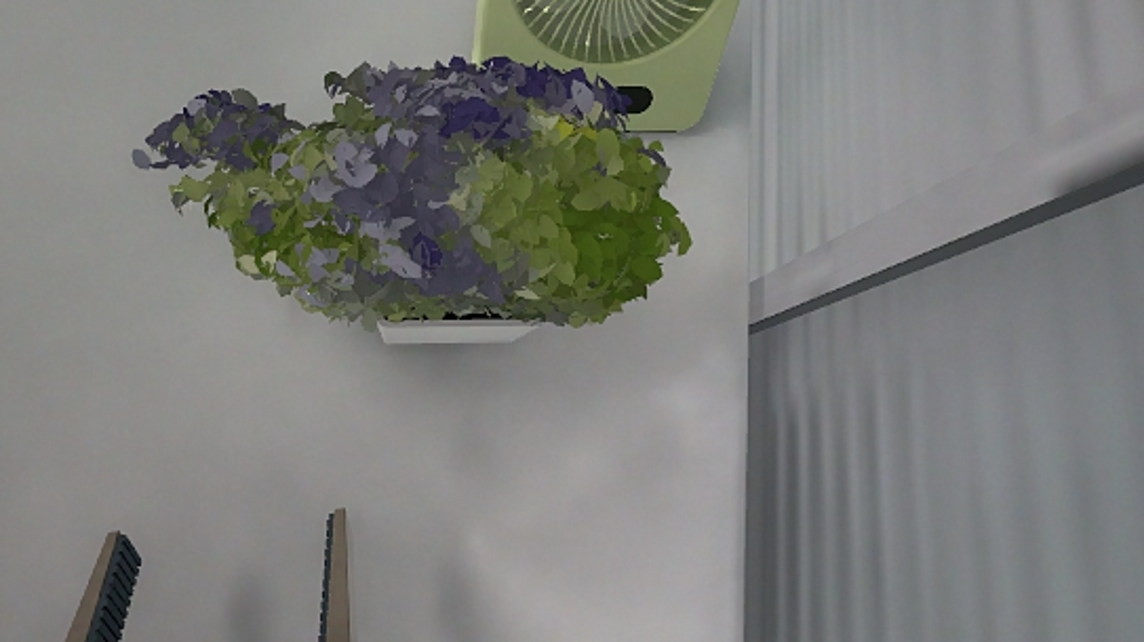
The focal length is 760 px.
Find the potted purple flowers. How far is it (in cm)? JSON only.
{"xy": [553, 205], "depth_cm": 27.0}
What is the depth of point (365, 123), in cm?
28.9
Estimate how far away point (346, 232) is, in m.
0.275
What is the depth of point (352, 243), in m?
0.285
